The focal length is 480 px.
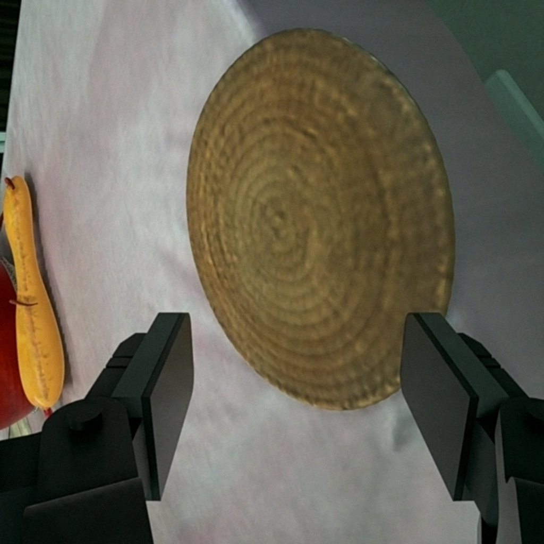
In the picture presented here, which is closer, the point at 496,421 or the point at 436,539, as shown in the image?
the point at 496,421

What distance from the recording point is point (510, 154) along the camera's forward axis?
25.9 centimetres

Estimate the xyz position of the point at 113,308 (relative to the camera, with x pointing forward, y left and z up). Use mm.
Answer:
(385, 127, -30)

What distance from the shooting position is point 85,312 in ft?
1.450

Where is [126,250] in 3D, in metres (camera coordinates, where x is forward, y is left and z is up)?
(0.345, 0.105, 0.015)

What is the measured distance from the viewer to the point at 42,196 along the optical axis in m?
0.478

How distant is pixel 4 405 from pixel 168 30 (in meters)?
0.488

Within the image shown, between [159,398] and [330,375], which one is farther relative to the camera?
[330,375]

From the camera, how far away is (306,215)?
190 mm

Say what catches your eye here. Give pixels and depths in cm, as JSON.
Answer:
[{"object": "yellow rubber chicken", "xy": [49, 364], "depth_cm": 49.2}, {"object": "brown woven round coaster", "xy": [304, 224], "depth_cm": 19.2}]

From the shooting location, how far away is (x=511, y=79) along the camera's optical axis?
0.794 metres

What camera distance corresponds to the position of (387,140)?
0.155 m

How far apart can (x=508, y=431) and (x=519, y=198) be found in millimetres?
200

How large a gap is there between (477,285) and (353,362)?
0.053m

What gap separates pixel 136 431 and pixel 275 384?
153 millimetres

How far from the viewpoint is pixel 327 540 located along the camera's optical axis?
0.742ft

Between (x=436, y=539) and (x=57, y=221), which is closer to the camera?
(x=436, y=539)

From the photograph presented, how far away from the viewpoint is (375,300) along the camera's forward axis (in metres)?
0.172
